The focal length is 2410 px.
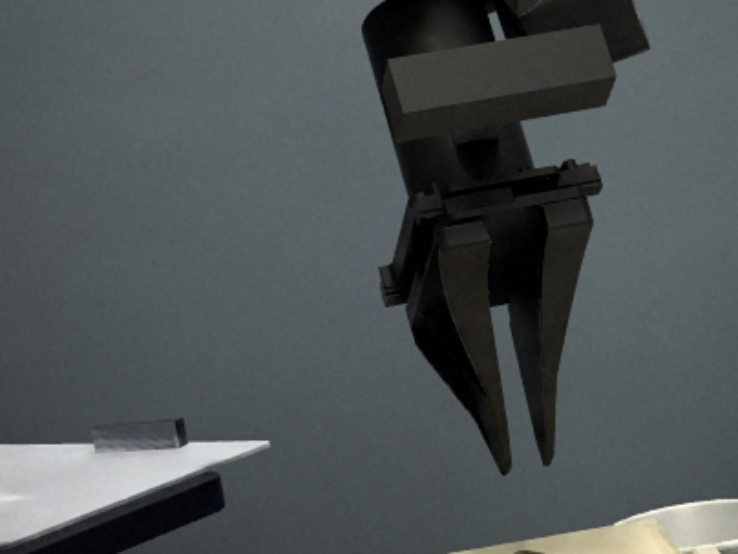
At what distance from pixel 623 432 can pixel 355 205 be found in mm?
332

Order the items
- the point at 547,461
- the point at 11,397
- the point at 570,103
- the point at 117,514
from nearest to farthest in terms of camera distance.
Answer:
the point at 570,103 → the point at 547,461 → the point at 117,514 → the point at 11,397

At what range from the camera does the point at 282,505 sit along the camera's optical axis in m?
2.151

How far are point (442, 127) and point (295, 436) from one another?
1195 mm

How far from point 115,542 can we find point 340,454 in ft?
3.153

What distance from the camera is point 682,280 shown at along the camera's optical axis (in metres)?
2.229

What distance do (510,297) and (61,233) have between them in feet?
3.469

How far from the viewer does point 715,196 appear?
7.322ft

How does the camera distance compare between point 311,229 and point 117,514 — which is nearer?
point 117,514

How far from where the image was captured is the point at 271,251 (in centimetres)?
213.3

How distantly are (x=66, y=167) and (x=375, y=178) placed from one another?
0.274 meters

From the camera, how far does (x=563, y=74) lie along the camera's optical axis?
0.971 metres

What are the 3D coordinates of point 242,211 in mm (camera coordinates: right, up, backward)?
(-112, 58, -2124)

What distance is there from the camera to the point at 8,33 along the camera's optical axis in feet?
6.771

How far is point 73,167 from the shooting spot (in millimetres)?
2085

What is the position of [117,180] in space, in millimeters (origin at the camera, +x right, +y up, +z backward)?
(-217, 84, -2095)

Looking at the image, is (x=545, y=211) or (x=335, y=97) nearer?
(x=545, y=211)

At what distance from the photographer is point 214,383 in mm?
2128

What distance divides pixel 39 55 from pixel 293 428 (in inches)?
15.60

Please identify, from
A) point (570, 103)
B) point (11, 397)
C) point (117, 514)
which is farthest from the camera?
point (11, 397)

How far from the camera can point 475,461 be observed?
7.193 ft

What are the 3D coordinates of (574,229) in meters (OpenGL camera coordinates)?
(0.085, 0.020, -0.999)
